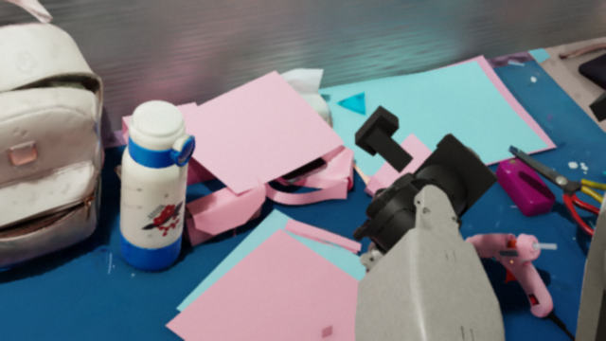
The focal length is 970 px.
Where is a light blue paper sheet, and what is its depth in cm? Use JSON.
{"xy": [266, 225], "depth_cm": 124.3}
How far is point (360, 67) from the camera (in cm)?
146.6
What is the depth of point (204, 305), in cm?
113.5
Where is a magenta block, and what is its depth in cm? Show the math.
Pixel: (525, 198)
Edges: (504, 161), (545, 212)
Size in the image = sqrt((545 - 504)^2 + (212 - 161)^2) = 65 px
Real size: about 9.2 cm
Depth = focal length * real size / size in the image = 970 * 9.2 / 65 = 137.3 cm
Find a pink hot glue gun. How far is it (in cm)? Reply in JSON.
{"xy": [519, 259], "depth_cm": 117.4}
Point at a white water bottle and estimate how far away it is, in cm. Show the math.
Pixel: (149, 210)
Edges: (121, 181), (185, 190)
Size in the image = sqrt((185 - 121)^2 + (190 - 181)^2) = 65 px
Real size: about 7.2 cm
Depth = focal length * real size / size in the image = 970 * 7.2 / 65 = 107.4 cm
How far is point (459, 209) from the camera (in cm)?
93.5
